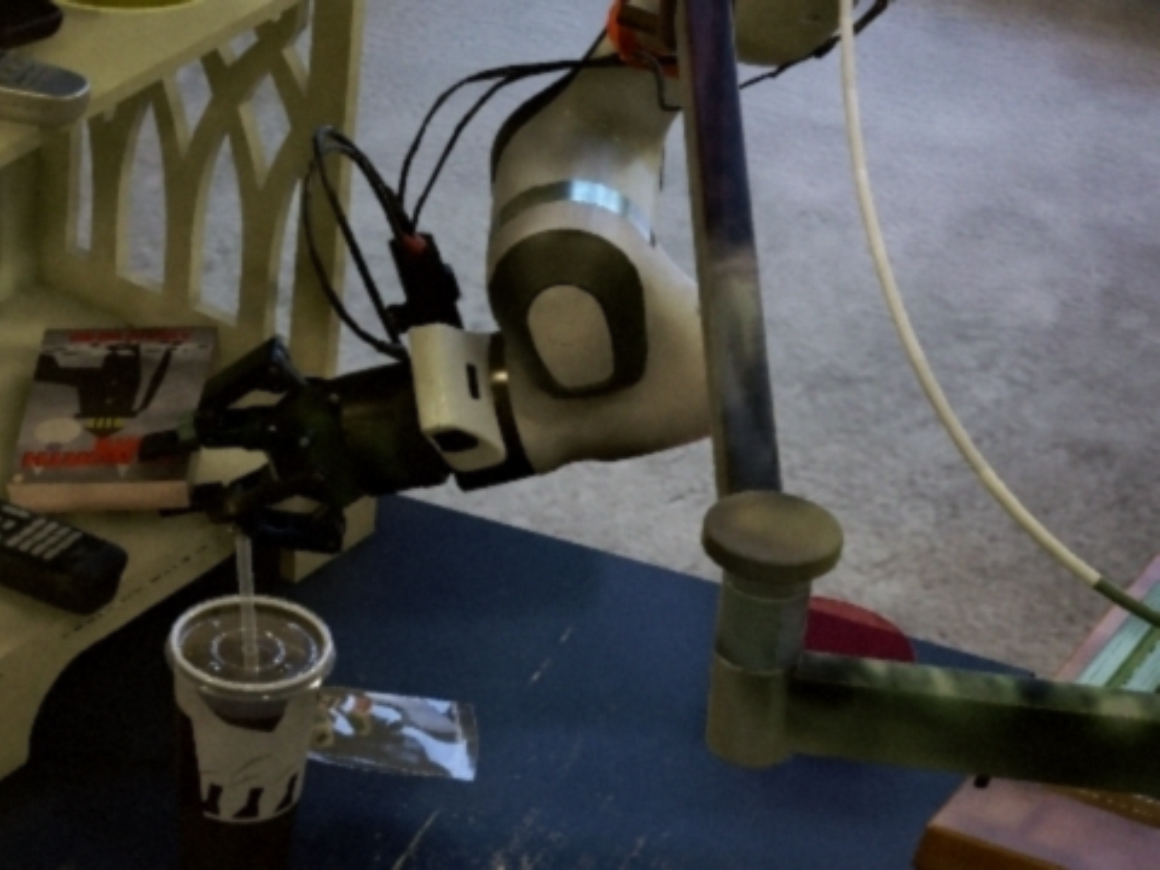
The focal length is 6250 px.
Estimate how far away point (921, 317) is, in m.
4.898
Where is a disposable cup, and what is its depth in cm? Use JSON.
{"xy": [238, 740], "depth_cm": 343.9}
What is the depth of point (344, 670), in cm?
371.5
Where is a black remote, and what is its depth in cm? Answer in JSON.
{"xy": [6, 535], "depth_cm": 360.0}
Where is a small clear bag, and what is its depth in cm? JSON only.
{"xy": [351, 716], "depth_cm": 364.2}
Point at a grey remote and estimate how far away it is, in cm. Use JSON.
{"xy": [18, 95], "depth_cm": 341.9}
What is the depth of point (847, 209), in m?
5.039
